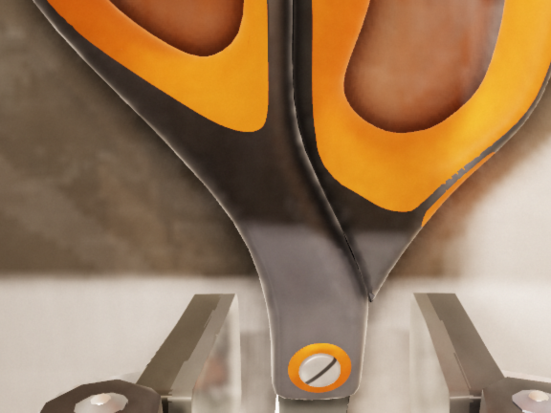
**Question:** Which way must you shift to be aligned with the point at (34,315): left or right?
**Answer:** left

**Question:** how far should the hand go to the side and up or down to be in front of the point at (51,362)
Say it as you would aloud.
**Answer:** left by fifty-eight millimetres; down by ten millimetres

**Question:** pointing at the point at (550,307): required horizontal and vertical move
Say it as you would aloud.
**Answer:** right by forty-four millimetres; up by three millimetres

**Question:** How far is the point at (550,307) beyond where the jaws currently end, along the gripper axis? Say it as you would aloud.
**Answer:** thirteen millimetres

**Question:** Measure how far the point at (34,315) sits above or below the gripper's centerline in the wrist view. Say it as you would aloud.
**Answer:** up by one millimetre

**Question:** Question for the scene: gripper goes 30 millimetres ahead in its facing direction — is the point at (51,362) still beyond it? Reply YES or NO.
**Answer:** NO

**Question:** By how much should the gripper move forward to bring its tips level with the point at (34,315)? Say it as you would aloud.
**Answer:** fourteen millimetres

